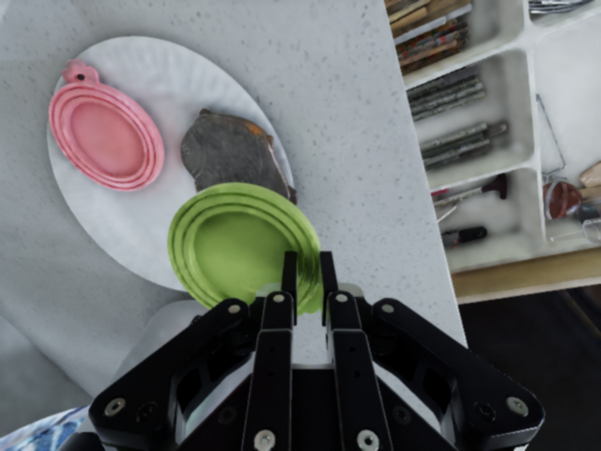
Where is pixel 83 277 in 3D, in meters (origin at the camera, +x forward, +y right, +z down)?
(0.364, -0.272, 0.065)

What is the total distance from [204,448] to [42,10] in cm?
30.6

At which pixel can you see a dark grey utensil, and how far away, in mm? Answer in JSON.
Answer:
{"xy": [462, 75], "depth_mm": 304}

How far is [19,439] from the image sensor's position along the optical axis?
354mm

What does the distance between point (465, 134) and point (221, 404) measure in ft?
1.20

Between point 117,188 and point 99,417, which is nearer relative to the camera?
point 99,417

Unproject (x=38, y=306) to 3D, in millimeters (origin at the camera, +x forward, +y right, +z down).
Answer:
(419, -378, 117)

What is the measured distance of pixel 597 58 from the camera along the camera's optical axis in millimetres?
288

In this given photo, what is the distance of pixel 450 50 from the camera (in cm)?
30.4

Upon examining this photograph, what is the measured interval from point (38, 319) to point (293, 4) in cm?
54.4

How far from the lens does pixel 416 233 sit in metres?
0.24

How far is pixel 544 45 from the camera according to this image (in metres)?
0.29

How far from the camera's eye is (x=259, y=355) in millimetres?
93

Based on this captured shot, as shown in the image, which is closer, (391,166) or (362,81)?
(362,81)

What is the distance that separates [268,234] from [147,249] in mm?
197

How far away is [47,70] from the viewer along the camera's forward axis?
237 millimetres

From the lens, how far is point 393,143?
211mm

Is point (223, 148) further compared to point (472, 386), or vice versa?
point (223, 148)
